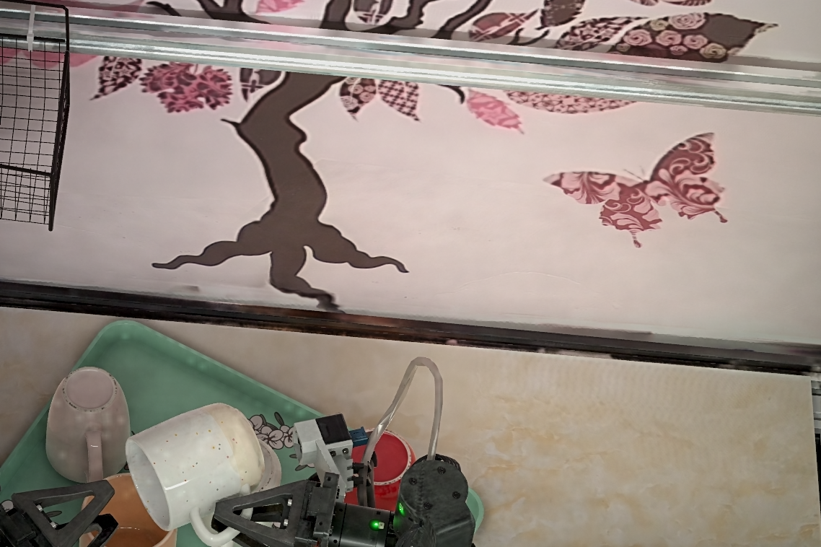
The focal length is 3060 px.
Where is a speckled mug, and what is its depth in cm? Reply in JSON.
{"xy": [224, 460], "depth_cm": 261.5}
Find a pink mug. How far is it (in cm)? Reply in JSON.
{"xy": [83, 407], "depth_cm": 287.4}
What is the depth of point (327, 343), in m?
3.077
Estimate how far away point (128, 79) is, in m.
2.855
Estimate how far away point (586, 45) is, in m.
2.803
